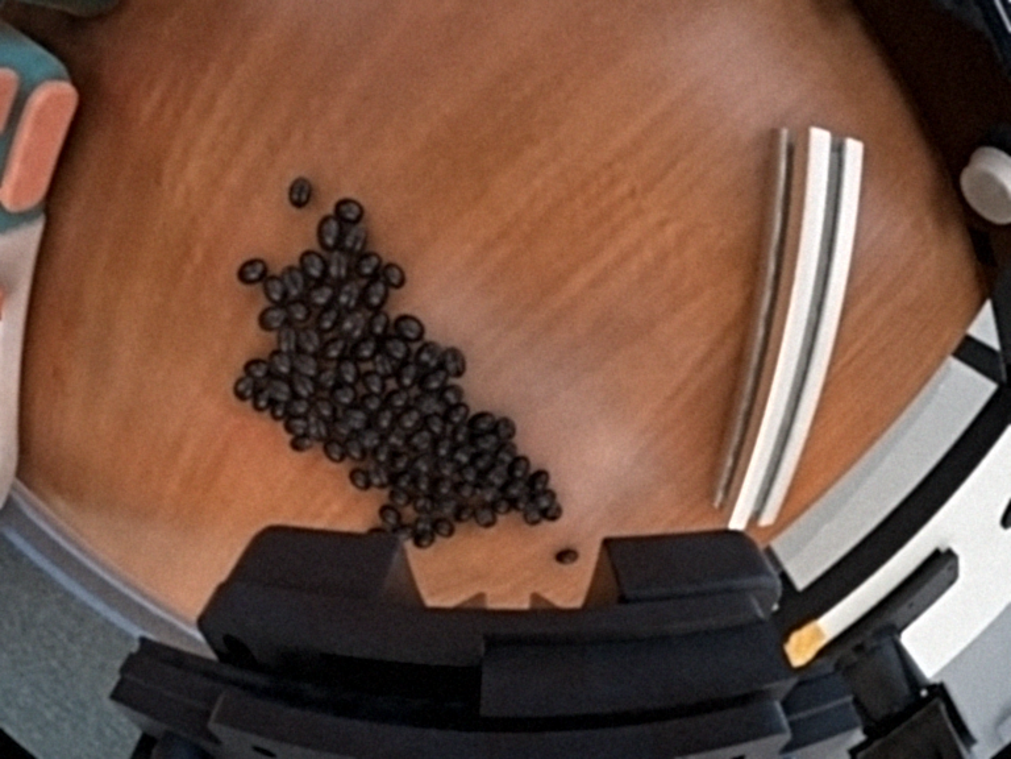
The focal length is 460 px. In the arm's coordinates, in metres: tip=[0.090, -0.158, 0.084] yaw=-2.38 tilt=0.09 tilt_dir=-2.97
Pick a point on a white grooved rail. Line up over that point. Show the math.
White grooved rail: pixel (744, 473)
Where the gripper would land: (504, 553)
Offset right in the picture ≈ 0.080 m
Offset up in the picture ≈ 0.047 m
Picture right, in the arm's axes = (cos(yaw), sin(yaw)) = (cos(-2.38), sin(-2.38)) = (-0.724, -0.690)
Picture up, in the arm's axes = (-sin(yaw), cos(yaw)) = (0.690, -0.724)
Move = offset right * picture right + offset up * picture up = 0.080 * (-0.724, -0.690) + 0.047 * (0.690, -0.724) = (-0.025, -0.089) m
Goal = tip + move = (0.090, -0.158) + (-0.025, -0.089) = (0.065, -0.247) m
Distance to move = sqrt((-0.025)^2 + (-0.089)^2) = 0.092 m
Lined up before the move (within 0.02 m)? 0.092 >= 0.02, so no
